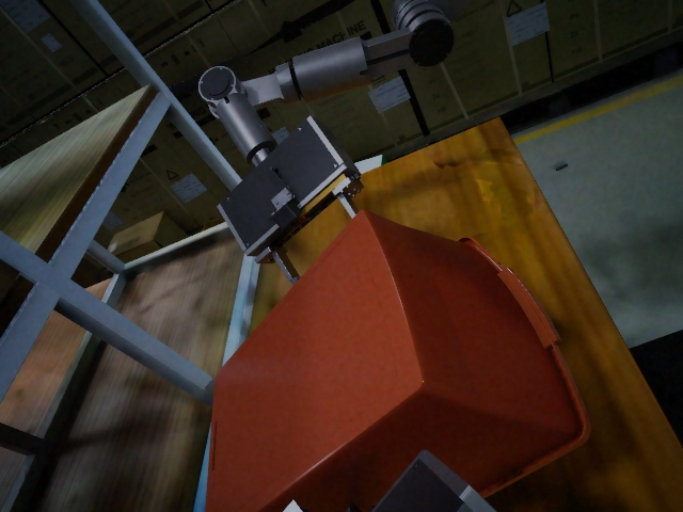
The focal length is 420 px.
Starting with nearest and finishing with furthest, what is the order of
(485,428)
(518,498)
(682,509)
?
(485,428) → (682,509) → (518,498)

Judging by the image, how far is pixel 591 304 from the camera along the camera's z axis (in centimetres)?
51.0

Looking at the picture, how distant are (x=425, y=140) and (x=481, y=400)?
6.589ft

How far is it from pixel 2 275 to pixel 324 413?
0.332 metres

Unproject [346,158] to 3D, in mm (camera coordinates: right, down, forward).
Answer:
(5, -109, 473)

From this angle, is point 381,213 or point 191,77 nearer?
point 381,213

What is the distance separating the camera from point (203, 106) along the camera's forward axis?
2010 mm

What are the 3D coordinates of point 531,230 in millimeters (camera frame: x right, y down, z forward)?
(277, -36, 617)

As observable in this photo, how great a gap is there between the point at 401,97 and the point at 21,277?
1842 millimetres

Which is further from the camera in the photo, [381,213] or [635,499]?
[381,213]

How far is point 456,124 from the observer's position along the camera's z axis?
2.094 m

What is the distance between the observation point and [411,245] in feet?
1.202

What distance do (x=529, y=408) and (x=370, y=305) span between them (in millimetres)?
125

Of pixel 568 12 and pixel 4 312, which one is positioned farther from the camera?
pixel 568 12

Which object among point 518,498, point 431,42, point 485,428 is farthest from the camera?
point 431,42

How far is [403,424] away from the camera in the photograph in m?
0.263

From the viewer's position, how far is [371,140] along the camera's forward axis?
215.2 cm

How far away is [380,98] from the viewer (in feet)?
6.534

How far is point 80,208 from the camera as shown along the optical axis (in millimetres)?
514

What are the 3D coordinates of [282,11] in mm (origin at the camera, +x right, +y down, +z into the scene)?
(-240, -994, 1724)

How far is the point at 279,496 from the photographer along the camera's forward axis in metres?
0.311

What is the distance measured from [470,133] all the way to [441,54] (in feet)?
0.991

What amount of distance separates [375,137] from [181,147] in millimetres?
985
